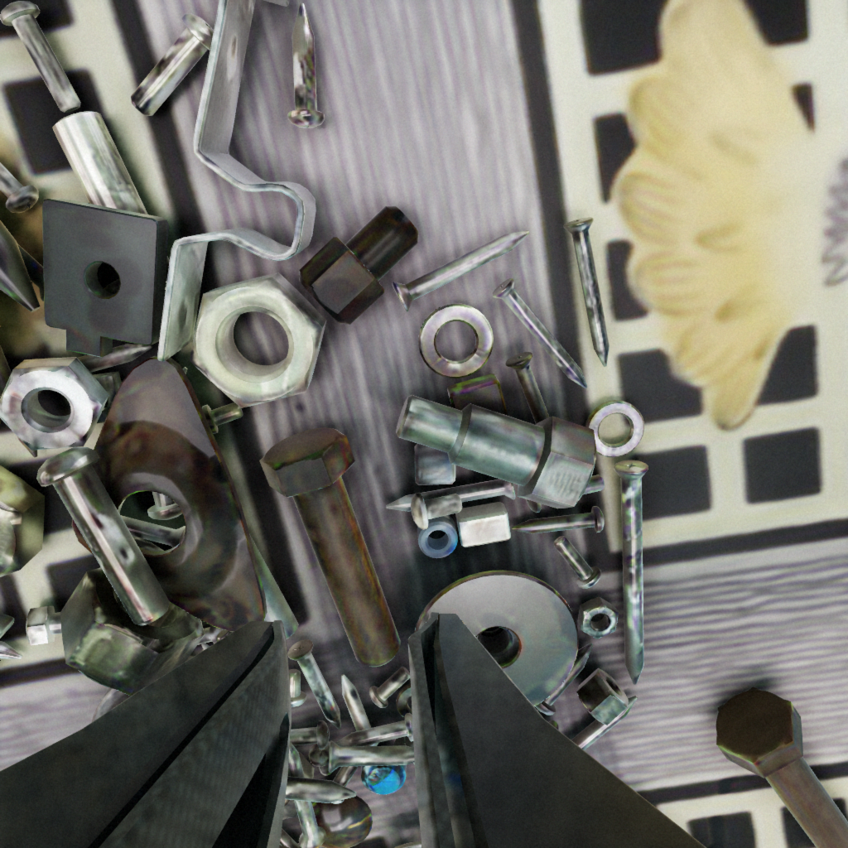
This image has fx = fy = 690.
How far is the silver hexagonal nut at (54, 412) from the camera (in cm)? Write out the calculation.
Physical size: about 1.5 cm
Edge pixels: (51, 357), (57, 448)
Size in pixels = sqrt((57 - 51)^2 + (448 - 357)^2) = 91 px
Depth = focal length * physical size / size in pixels = 690 * 1.5 / 91 = 11.4 cm
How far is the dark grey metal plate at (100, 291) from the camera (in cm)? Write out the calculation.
Physical size: about 2.3 cm
Edge pixels: (97, 356), (106, 207)
Size in pixels = sqrt((106 - 97)^2 + (356 - 207)^2) = 149 px
Depth = focal length * physical size / size in pixels = 690 * 2.3 / 149 = 10.7 cm
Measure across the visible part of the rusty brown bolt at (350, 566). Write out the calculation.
Physical size: about 4.8 cm
Edge pixels: (296, 434), (389, 661)
Size in pixels = sqrt((389 - 296)^2 + (661 - 434)^2) = 245 px
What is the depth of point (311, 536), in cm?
12.2
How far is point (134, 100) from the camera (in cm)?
10.6
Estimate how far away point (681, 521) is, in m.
0.14
